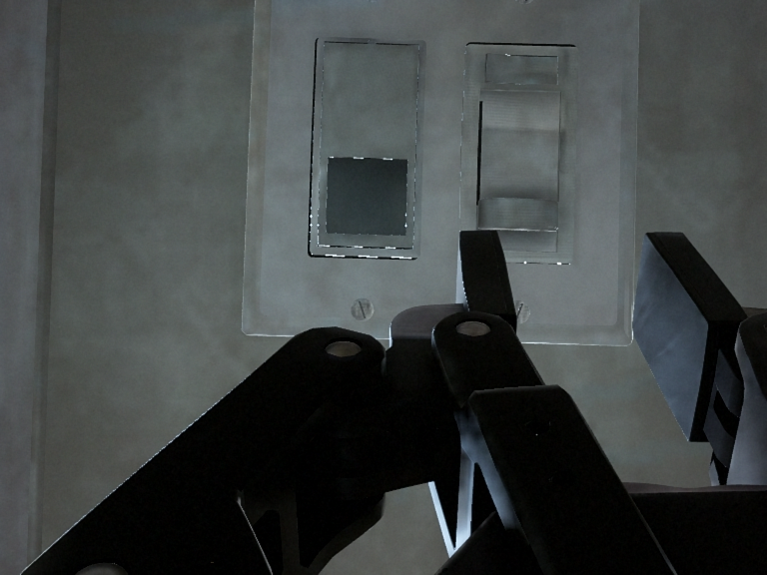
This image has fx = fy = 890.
Question: Along the gripper's pointing direction, would the point at (155, 321) lie beyond a 34 mm advance?
Answer: yes

Question: Would you say the point at (442, 3) is less than 72 mm from the gripper's fingertips?
Answer: no

Question: What's the approach-axis offset to the point at (50, 335) from the fingertips?
Answer: 80 mm

Question: Is the gripper more to the left than the point at (50, 335) is?
Answer: no

Question: What's the left-right separation from the fingertips to the point at (155, 321)?
Answer: left by 105 mm

